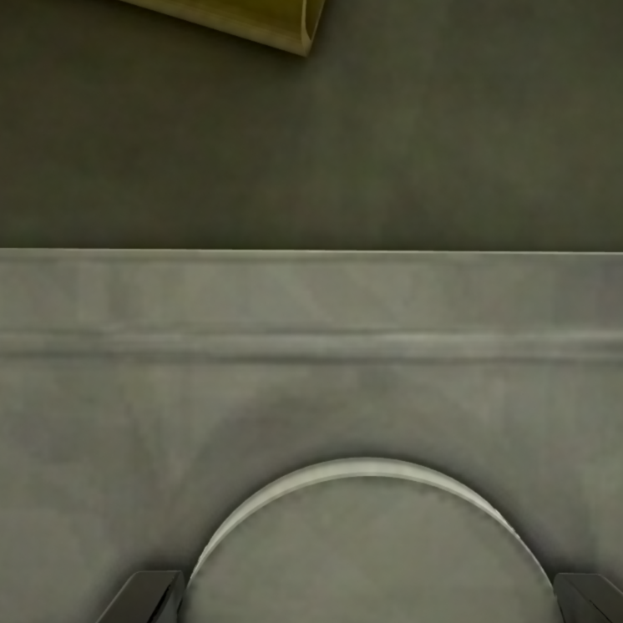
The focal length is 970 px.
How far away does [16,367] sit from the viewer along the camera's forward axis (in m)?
0.131

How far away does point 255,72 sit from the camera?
0.179 meters

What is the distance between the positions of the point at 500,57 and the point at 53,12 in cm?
8.2

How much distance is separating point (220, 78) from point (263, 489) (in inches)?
3.28

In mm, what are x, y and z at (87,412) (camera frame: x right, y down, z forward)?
(-30, 14, 131)

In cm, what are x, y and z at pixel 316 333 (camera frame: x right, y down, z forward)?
(0.1, 0.3, 12.8)

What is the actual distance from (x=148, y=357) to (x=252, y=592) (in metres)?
0.034

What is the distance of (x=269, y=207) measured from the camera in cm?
17.9

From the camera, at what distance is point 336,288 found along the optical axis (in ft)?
0.417

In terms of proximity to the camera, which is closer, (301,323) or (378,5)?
(301,323)

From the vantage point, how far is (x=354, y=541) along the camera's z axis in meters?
0.118

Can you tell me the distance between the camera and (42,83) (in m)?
0.179

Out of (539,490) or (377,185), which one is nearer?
(539,490)

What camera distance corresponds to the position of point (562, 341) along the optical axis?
12.8 centimetres

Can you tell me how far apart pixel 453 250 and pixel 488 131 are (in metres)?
0.023

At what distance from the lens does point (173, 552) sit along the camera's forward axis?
0.428ft

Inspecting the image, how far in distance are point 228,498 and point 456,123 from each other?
0.086 metres

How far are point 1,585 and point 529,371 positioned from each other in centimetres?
7.8

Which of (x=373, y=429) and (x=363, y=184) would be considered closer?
(x=373, y=429)

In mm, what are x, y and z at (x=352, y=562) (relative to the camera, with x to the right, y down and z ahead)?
(5, 31, 118)

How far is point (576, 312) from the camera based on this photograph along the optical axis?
0.416ft
